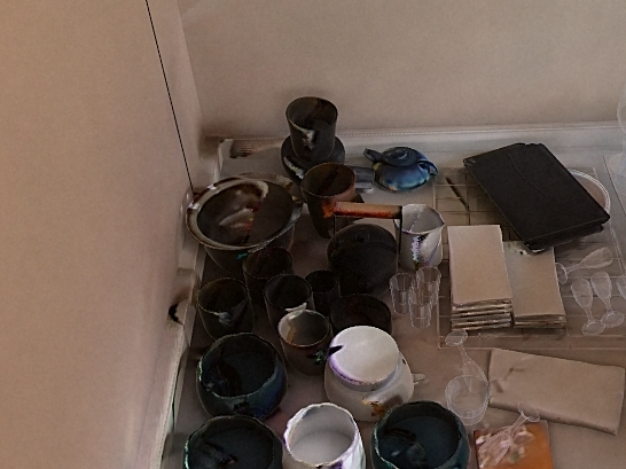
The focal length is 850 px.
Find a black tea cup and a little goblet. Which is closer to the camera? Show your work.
Black tea cup: at (228, 313), depth ≈ 108.5 cm
Little goblet: at (494, 446), depth ≈ 97.2 cm
Comparison: 97.2 < 108.5
Closer to the camera: little goblet
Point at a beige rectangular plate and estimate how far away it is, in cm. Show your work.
Position in the image: (477, 268)
Edges: (449, 266), (504, 261)
Apparent span = √((504 − 449)² + (266 − 261)²) = 55 px
Actual span ≈ 7.5 cm
Depth = focal length × actual span ÷ apparent span = 850 × 7.5 ÷ 55 = 115.9 cm
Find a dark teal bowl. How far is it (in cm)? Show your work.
Position in the image: (428, 456)
Edges: (370, 448), (470, 448)
Apparent span = 470 − 370 = 100 px
Actual span ≈ 11.3 cm
Depth = focal length × actual span ÷ apparent span = 850 × 11.3 ÷ 100 = 96.0 cm
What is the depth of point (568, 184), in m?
1.31
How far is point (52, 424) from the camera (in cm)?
72.1
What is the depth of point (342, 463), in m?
0.92
